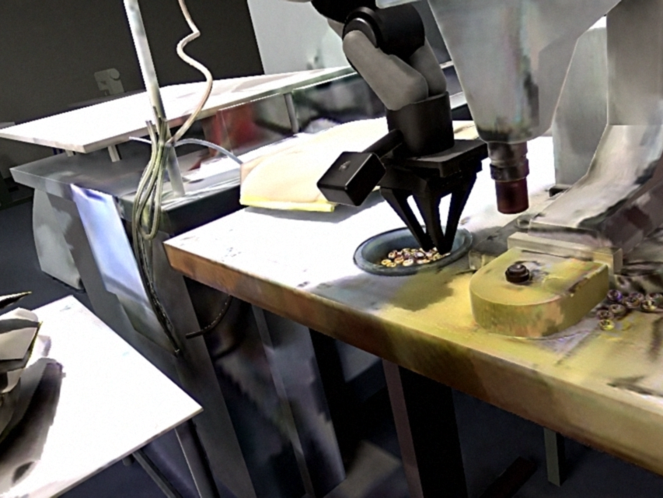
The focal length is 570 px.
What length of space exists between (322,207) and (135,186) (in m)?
0.570

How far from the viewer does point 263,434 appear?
1186 mm

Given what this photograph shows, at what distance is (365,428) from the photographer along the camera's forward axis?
4.757 feet

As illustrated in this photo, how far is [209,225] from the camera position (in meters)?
0.792

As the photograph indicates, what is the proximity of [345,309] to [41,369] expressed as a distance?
2.813 feet

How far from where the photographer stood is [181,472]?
1444mm

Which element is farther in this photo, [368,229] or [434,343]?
[368,229]

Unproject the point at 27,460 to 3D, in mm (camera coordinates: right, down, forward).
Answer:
(-443, 308, 837)

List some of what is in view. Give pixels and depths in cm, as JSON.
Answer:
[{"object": "small metallic rivets", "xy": [605, 325], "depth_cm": 36.9}, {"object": "beige hose", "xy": [179, 133], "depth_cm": 91.9}]

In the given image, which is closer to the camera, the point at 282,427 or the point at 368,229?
the point at 368,229

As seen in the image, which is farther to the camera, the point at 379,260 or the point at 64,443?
the point at 64,443

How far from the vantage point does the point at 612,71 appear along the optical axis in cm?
47.9

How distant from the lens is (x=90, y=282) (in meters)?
1.916

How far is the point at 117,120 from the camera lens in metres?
1.292

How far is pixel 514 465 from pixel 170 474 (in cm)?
84.0

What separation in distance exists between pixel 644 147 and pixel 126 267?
39.27 inches

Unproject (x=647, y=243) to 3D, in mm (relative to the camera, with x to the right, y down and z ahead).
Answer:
(244, -4, 434)

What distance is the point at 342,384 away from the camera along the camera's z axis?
4.388ft
